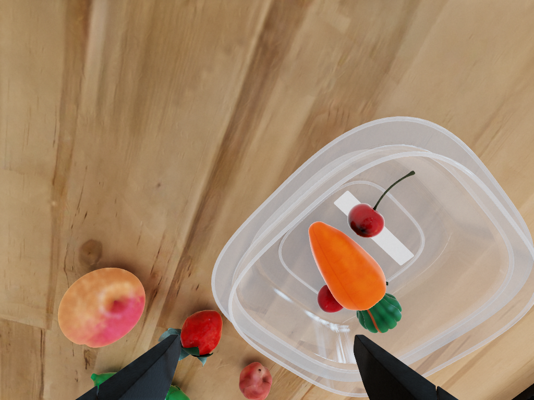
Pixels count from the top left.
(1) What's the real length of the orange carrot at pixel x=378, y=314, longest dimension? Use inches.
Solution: 3.6 in.
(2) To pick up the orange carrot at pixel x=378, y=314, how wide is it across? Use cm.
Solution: 3.8 cm.
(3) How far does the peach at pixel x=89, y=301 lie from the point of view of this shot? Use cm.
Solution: 16.0 cm.
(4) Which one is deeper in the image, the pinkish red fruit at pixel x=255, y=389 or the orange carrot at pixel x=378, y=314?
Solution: The pinkish red fruit.
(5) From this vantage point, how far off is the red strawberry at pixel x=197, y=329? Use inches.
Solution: 7.8 in.
